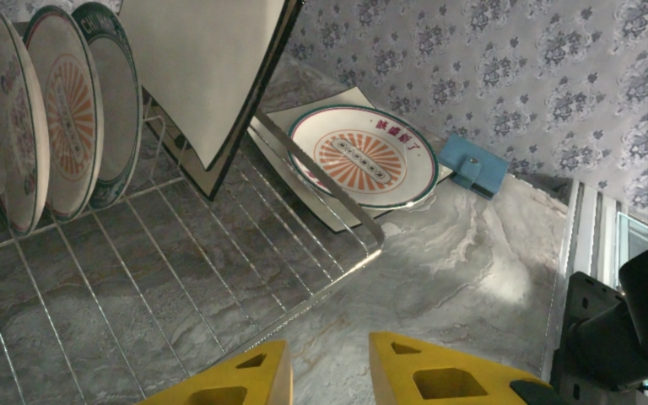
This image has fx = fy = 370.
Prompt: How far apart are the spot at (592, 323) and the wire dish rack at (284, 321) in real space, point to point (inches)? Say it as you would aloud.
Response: Twelve inches

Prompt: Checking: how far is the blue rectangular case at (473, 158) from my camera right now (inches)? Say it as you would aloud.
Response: Twenty-one inches

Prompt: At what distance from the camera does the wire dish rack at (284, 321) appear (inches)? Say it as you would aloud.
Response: Nine inches

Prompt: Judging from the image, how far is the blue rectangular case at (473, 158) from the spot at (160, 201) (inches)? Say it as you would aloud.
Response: Seventeen inches

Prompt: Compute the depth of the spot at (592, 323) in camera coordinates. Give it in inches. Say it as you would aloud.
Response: Fourteen inches

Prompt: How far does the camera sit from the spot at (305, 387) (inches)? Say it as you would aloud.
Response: Twelve inches

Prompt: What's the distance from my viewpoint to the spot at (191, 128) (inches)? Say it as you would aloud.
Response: Thirteen inches

